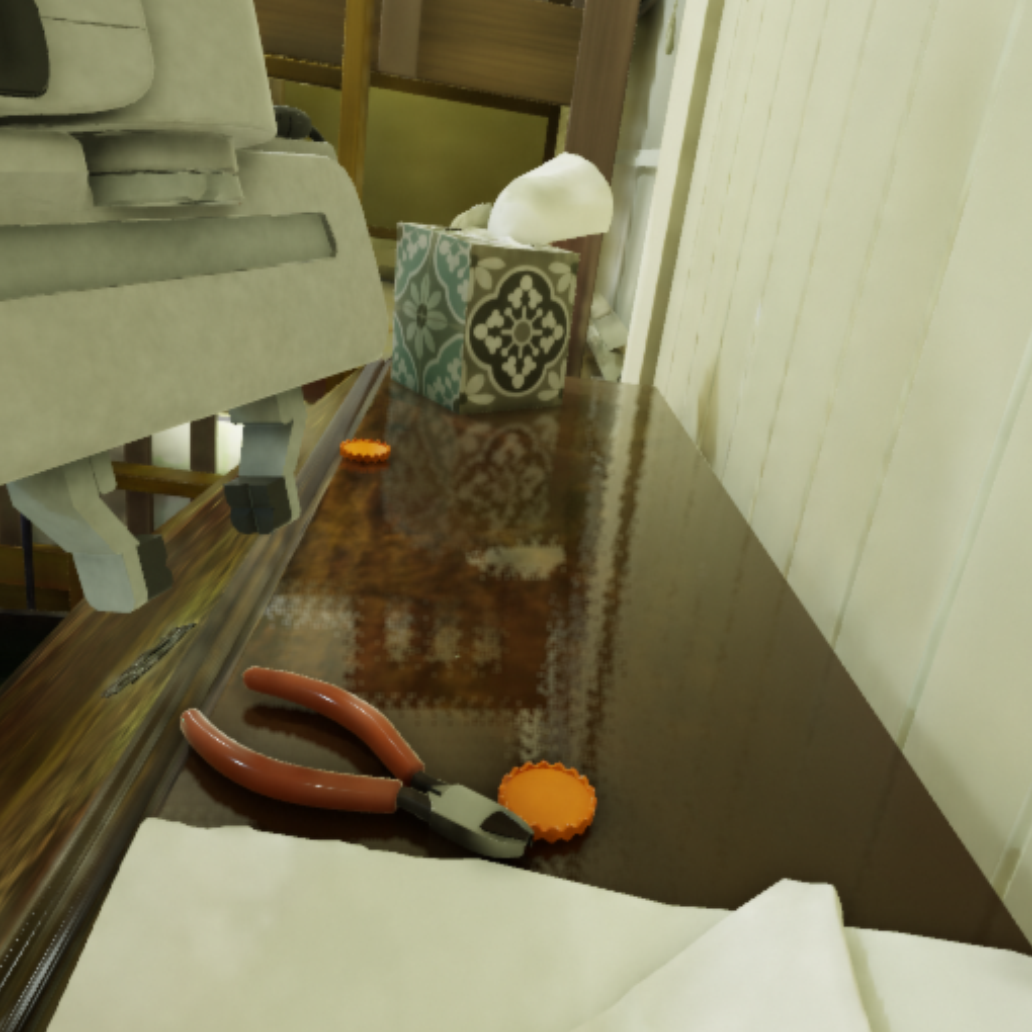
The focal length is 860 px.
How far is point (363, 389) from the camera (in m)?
0.719
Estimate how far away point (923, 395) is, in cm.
40.4
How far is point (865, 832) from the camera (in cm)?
29.4
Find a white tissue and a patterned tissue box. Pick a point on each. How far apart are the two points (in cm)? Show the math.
White tissue: pixel (585, 205), depth: about 72.3 cm
Patterned tissue box: pixel (488, 310), depth: about 66.5 cm
Difference across the image: about 12.6 cm
Depth difference = 72.3 - 66.5 = 5.8 cm
Total distance = sqrt(difference across the image^2 + depth difference^2) = sqrt(12.6^2 + 5.8^2) = 13.9 cm
